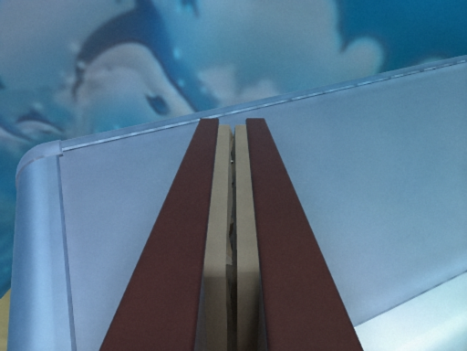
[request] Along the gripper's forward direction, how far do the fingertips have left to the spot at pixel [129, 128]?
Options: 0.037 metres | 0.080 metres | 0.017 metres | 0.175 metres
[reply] 0.037 metres
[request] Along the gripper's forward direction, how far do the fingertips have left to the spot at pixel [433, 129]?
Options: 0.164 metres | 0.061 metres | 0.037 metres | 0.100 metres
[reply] 0.037 metres
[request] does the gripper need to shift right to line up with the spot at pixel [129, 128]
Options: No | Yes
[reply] No
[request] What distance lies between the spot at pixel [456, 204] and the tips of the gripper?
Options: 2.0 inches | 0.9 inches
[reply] 2.0 inches
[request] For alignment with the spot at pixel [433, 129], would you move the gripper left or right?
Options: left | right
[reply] right
